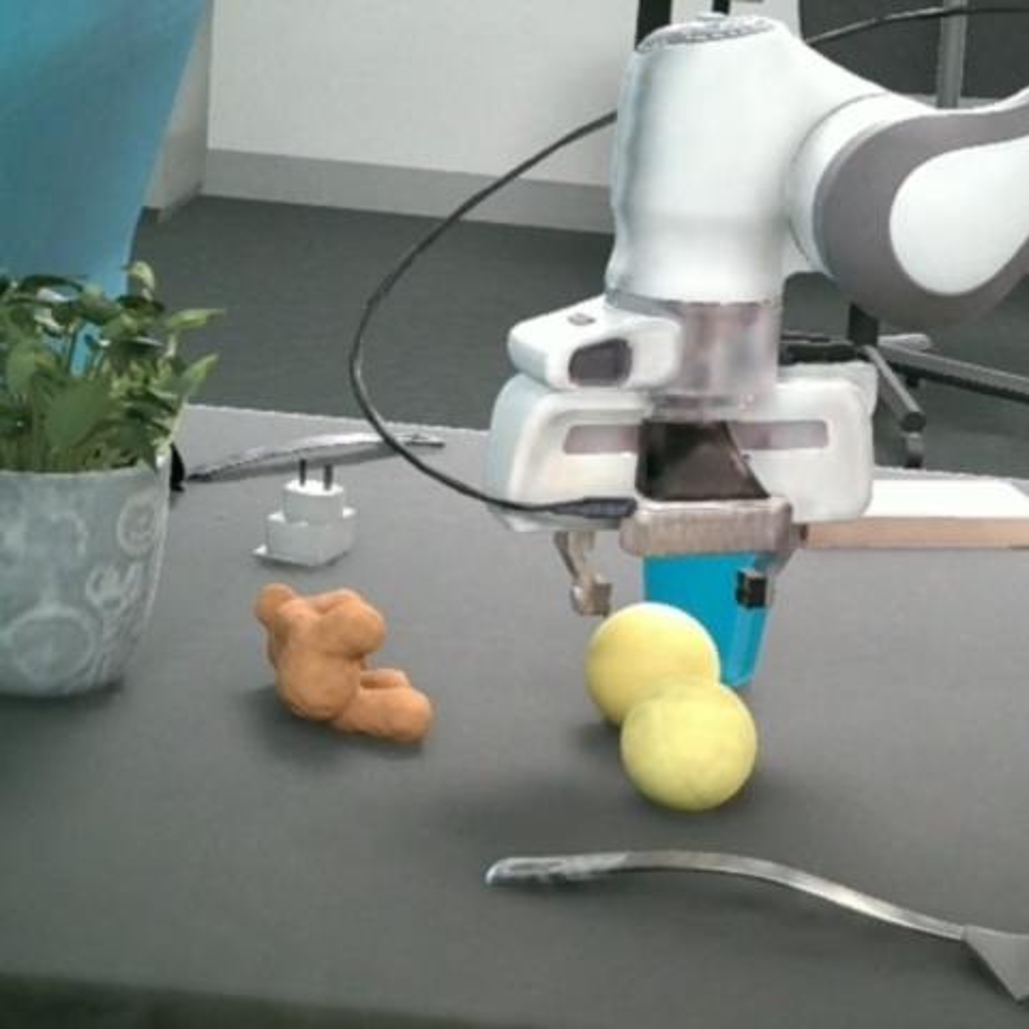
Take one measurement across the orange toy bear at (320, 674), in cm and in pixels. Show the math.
Real size ~ 5.8 cm
Edges: (281, 696), (383, 640)
Size in the image = sqrt((383 - 281)**2 + (696 - 640)**2) = 116 px
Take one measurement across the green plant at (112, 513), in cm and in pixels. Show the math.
Real size ~ 19.8 cm
Edges: (112, 300), (112, 681)
Size in the image = 681 - 300 = 381 px
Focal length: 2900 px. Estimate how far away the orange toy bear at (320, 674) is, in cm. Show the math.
Depth = focal length * real size / size in the image = 2900 * 5.8 / 116 = 145.0 cm
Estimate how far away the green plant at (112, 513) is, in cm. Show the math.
Depth = focal length * real size / size in the image = 2900 * 19.8 / 381 = 150.7 cm
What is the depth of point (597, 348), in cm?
138.8
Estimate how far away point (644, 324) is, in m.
1.392
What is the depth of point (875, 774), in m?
1.472
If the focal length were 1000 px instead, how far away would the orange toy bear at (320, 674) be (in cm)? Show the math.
Depth = focal length * real size / size in the image = 1000 * 5.8 / 116 = 50.0 cm
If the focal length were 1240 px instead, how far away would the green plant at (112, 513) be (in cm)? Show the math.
Depth = focal length * real size / size in the image = 1240 * 19.8 / 381 = 64.4 cm
